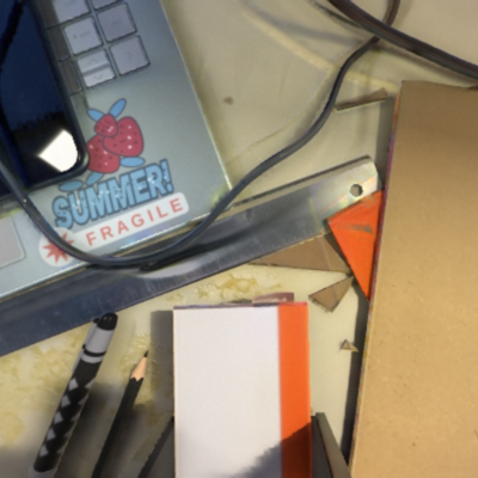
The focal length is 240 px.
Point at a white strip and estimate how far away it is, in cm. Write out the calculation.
Position in the image: (259, 356)
Endpoints: (174, 386), (309, 384)
Span in pixels = sqrt((309 - 174)**2 + (386 - 384)**2) = 135 px
Real span ~ 5.8 cm
Distance from the camera = focal length * real span / span in pixels = 240 * 5.8 / 135 = 10.3 cm
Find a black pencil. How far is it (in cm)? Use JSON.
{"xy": [116, 428], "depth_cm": 13.0}
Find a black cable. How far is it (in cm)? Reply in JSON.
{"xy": [190, 237], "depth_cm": 12.1}
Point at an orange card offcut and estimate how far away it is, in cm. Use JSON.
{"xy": [357, 226], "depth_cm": 13.2}
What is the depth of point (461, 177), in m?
0.128
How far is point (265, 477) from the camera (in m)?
0.103
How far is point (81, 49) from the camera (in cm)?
12.7
